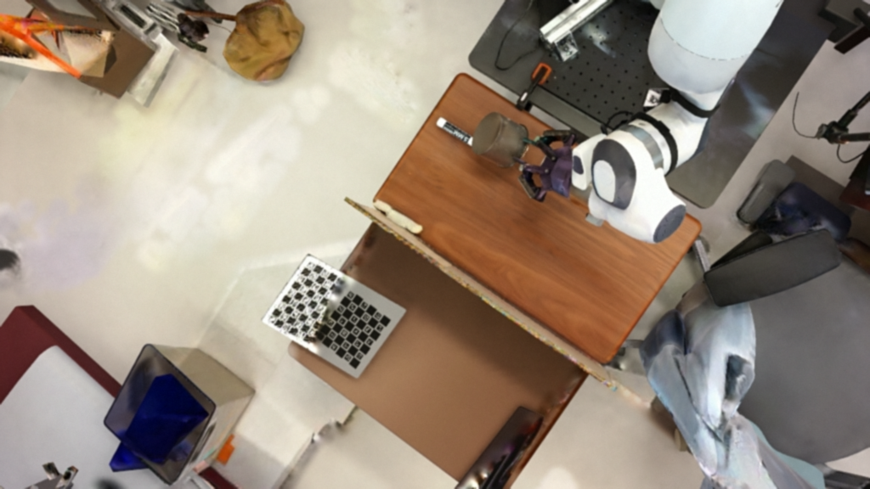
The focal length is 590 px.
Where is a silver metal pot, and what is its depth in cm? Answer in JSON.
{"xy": [494, 143], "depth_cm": 112.3}
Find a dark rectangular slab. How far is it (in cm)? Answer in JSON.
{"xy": [495, 472], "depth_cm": 133.3}
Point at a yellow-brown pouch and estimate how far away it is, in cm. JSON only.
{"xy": [261, 57], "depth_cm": 207.5}
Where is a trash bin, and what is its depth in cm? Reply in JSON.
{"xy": [169, 418], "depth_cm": 188.3}
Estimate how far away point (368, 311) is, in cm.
136.5
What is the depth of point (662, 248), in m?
1.204
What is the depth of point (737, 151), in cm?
121.2
